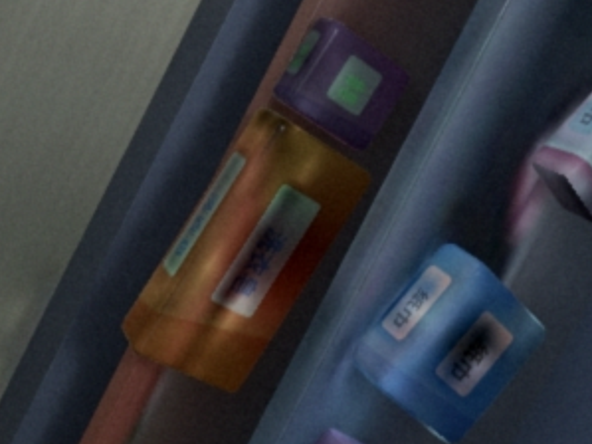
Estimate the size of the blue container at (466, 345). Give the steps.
True size: about 13.9 cm
Edges: (398, 404), (501, 283)
Size in pixels = sqrt((501 - 398)^2 + (404 - 283)^2) = 159 px
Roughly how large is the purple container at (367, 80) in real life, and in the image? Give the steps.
True size: about 14.2 cm
Edges: (295, 52), (389, 113)
Size in pixels = sqrt((389 - 295)^2 + (113 - 52)^2) = 112 px
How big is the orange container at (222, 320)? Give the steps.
True size: about 31.8 cm
Edges: (172, 368), (318, 139)
Size in pixels = sqrt((318 - 172)^2 + (368 - 139)^2) = 272 px
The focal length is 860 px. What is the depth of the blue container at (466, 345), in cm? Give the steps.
Distance = focal length * true size / size in pixels = 860 * 13.9 / 159 = 75.2 cm
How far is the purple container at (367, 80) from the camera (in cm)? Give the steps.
Distance = focal length * true size / size in pixels = 860 * 14.2 / 112 = 109.0 cm
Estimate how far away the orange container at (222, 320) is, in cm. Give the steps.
Distance = focal length * true size / size in pixels = 860 * 31.8 / 272 = 100.5 cm
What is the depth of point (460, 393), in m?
0.770
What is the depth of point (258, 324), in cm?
104.1
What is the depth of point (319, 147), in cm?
100.9
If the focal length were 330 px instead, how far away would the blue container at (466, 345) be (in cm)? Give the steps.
Distance = focal length * true size / size in pixels = 330 * 13.9 / 159 = 28.8 cm
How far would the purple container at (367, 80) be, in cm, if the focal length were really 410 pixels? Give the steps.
Distance = focal length * true size / size in pixels = 410 * 14.2 / 112 = 52.0 cm
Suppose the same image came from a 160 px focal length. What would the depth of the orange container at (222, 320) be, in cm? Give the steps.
Distance = focal length * true size / size in pixels = 160 * 31.8 / 272 = 18.7 cm
